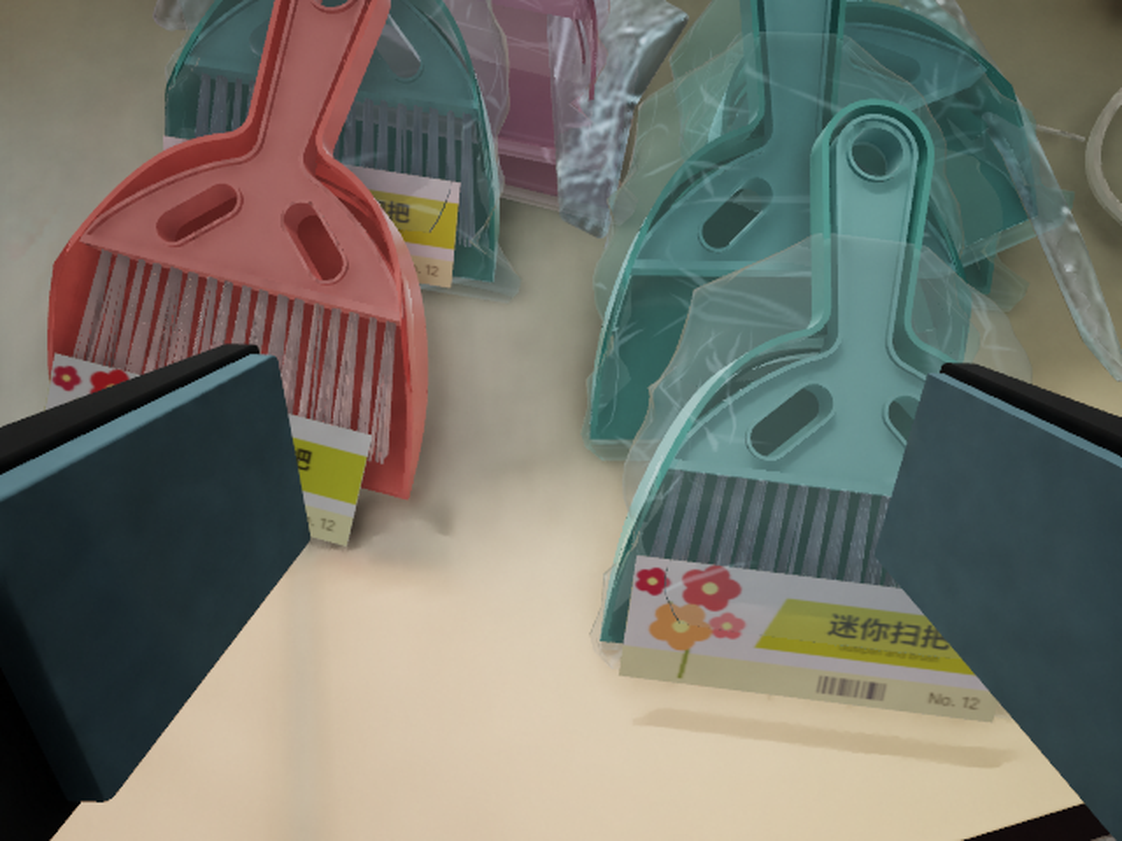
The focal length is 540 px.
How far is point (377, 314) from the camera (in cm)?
17.8
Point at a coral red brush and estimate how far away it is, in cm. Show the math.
Pixel: (369, 282)
Opposite edges: (101, 215), (366, 231)
Apparent size = sqrt((366 - 101)^2 + (231 - 215)^2) = 265 px
Actual size ≈ 9.2 cm
Depth = focal length * actual size / apparent size = 540 * 9.2 / 265 = 18.7 cm
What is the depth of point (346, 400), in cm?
18.6
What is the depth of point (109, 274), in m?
0.196
